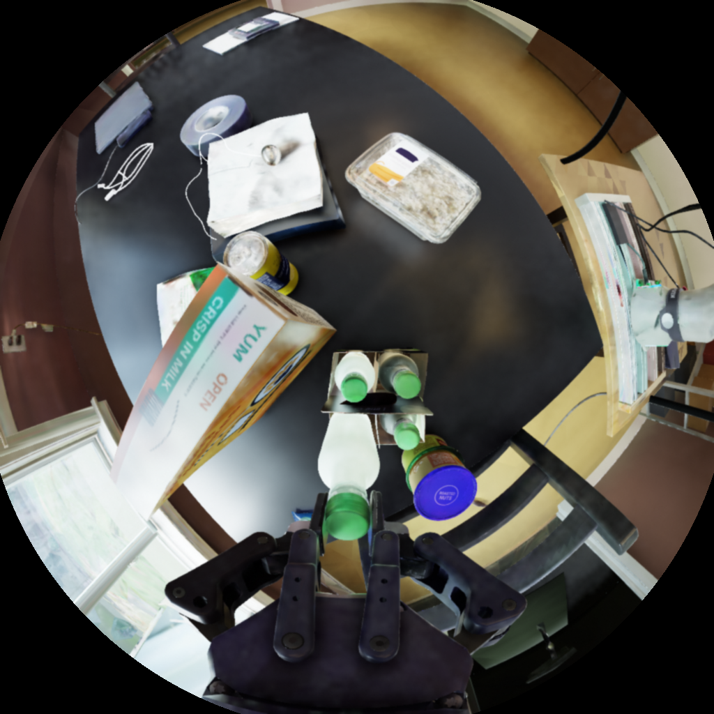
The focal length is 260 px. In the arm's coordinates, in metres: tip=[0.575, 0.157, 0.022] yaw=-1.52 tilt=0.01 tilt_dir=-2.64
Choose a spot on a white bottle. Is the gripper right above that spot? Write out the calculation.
White bottle: at (342, 455)
Spot straight below the gripper: (348, 498)
Error right in the picture ≈ -0.005 m
Error up in the picture ≈ 0.018 m
Picture right, in the arm's axes = (cos(yaw), sin(yaw)) = (cos(-1.52), sin(-1.52)) = (0.051, -0.999)
Picture up, in the arm's axes = (-sin(yaw), cos(yaw)) = (0.999, 0.051)
Move = error right · picture right + error up · picture up = -0.005 · (0.051, -0.999) + 0.018 · (0.999, 0.051) = (0.018, 0.006) m
New position = tip + move = (0.575, 0.157) + (0.018, 0.006) = (0.593, 0.163) m
Length of the move = √(0.018² + 0.006²) = 0.019 m
Lined up (within 0.02 m)? 0.019 < 0.02, so yes
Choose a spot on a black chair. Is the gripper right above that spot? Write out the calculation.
Black chair: at (602, 517)
Spot straight below the gripper: (348, 498)
Error right in the picture ≈ 0.344 m
Error up in the picture ≈ -0.132 m
Picture right, in the arm's axes = (cos(yaw), sin(yaw)) = (cos(-1.52), sin(-1.52)) = (0.051, -0.999)
Picture up, in the arm's axes = (-sin(yaw), cos(yaw)) = (0.999, 0.051)
Move = error right · picture right + error up · picture up = 0.344 · (0.051, -0.999) + (-0.132) · (0.999, 0.051) = (-0.114, -0.350) m
New position = tip + move = (0.575, 0.157) + (-0.114, -0.350) = (0.461, -0.193) m
Length of the move = √((-0.114)² + (-0.350)²) = 0.368 m
Lined up (within 0.02 m)? 0.368 ≥ 0.02, so no
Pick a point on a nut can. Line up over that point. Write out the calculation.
Nut can: at (431, 472)
Spot straight below the gripper: (348, 498)
Error right in the picture ≈ 0.100 m
Error up in the picture ≈ -0.068 m (measured parallel to the ground, though from here the point appears above the landing spot)
Picture right, in the arm's axes = (cos(yaw), sin(yaw)) = (cos(-1.52), sin(-1.52)) = (0.051, -0.999)
Picture up, in the arm's axes = (-sin(yaw), cos(yaw)) = (0.999, 0.051)
Move = error right · picture right + error up · picture up = 0.100 · (0.051, -0.999) + (-0.068) · (0.999, 0.051) = (-0.063, -0.103) m
New position = tip + move = (0.575, 0.157) + (-0.063, -0.103) = (0.512, 0.054) m
Length of the move = √((-0.063)² + (-0.103)²) = 0.121 m
Lined up already (within 0.02 m)? 0.121 ≥ 0.02, so no
